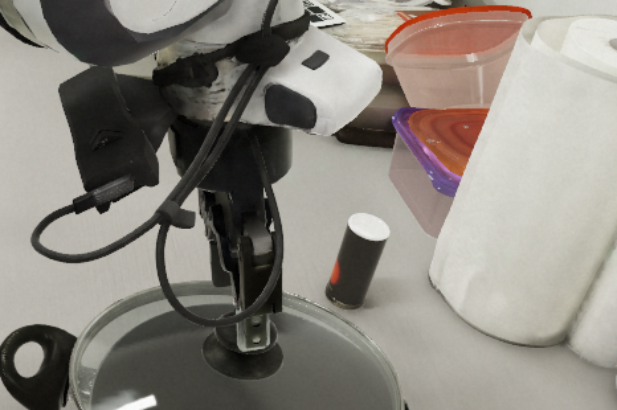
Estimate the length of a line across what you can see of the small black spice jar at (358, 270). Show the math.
Physical span ≈ 3.9 cm
Edges: (335, 262), (373, 276)
Span in pixels = √((373 − 335)² + (276 − 262)²) = 40 px
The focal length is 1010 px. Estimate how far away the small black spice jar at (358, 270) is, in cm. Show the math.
Distance = focal length × physical span ÷ span in pixels = 1010 × 3.9 ÷ 40 = 98.5 cm
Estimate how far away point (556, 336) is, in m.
1.005
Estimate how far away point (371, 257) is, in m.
0.959
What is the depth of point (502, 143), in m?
0.923
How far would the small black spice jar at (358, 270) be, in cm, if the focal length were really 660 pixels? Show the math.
Distance = focal length × physical span ÷ span in pixels = 660 × 3.9 ÷ 40 = 64.3 cm
